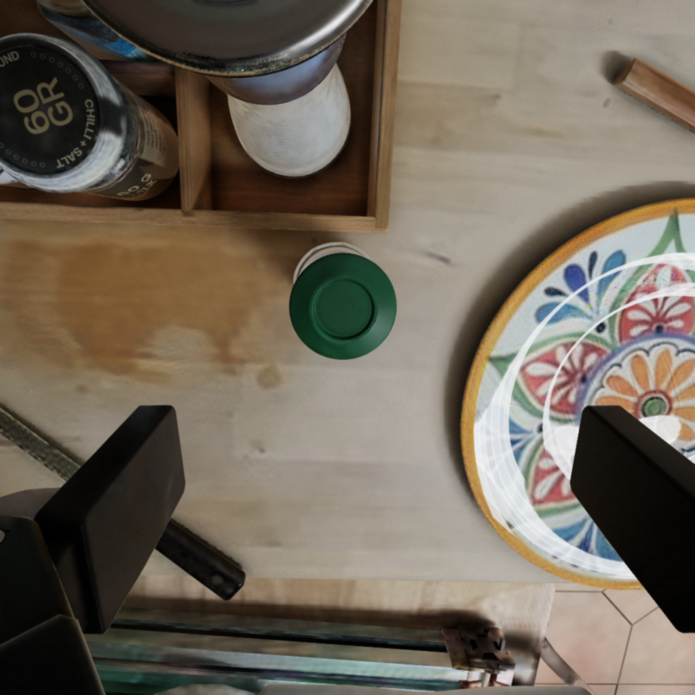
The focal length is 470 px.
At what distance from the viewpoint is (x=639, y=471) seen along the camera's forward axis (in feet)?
0.262

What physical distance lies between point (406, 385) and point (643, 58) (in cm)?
23.2

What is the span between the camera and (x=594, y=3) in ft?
0.845

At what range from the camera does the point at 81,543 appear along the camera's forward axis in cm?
6.5

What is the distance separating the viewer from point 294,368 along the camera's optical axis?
0.986ft

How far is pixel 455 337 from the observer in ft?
0.985

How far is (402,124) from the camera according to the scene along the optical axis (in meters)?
0.268

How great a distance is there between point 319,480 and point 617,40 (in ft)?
1.043

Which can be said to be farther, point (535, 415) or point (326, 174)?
point (535, 415)

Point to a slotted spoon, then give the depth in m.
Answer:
(173, 546), 0.312 m

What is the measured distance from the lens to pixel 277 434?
0.311 meters

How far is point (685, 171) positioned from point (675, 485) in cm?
28.9

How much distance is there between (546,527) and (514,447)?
6.5cm

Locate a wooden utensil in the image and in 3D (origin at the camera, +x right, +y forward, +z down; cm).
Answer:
[679,96], at (18.3, 25.9, -13.8)

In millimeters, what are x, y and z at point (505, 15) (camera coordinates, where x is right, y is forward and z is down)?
(87, 257, -181)

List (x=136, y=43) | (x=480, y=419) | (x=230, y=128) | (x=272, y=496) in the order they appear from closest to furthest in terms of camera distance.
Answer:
(x=136, y=43) < (x=230, y=128) < (x=480, y=419) < (x=272, y=496)

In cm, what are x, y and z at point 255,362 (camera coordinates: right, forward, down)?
(-5.8, 29.8, 0.9)

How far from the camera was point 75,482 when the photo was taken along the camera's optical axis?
2.80 inches

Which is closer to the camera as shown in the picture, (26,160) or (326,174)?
(26,160)
